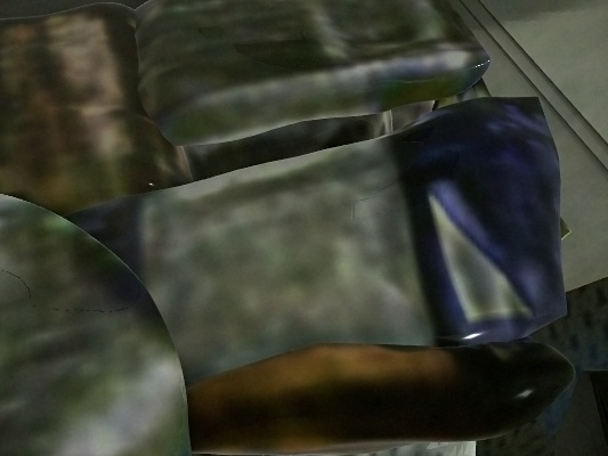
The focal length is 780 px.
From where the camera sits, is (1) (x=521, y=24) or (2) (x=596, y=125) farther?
(2) (x=596, y=125)

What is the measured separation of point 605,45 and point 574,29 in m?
0.013

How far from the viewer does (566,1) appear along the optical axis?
0.597 feet

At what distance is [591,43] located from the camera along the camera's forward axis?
7.66 inches

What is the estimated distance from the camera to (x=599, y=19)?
0.189 metres

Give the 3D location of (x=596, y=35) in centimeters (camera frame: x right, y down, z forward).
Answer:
(7.2, -4.8, 19.3)

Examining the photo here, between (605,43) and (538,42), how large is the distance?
0.065ft

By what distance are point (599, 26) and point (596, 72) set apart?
0.050ft

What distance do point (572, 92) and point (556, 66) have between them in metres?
0.013

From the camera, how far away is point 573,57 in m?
0.196

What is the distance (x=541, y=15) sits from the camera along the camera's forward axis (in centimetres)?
18.3

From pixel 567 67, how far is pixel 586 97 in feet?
0.049

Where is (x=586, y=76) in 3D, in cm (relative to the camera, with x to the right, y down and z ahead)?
(7.4, -3.9, 20.3)

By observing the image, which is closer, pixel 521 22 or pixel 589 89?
pixel 521 22

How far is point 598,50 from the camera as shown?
0.197m

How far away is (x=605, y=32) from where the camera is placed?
19.3 cm

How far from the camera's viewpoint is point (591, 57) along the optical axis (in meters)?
0.198

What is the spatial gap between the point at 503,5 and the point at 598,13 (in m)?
0.027

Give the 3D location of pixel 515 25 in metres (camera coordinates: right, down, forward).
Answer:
(0.050, -0.048, 0.183)

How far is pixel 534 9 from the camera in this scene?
18.1 cm

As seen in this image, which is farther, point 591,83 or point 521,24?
point 591,83
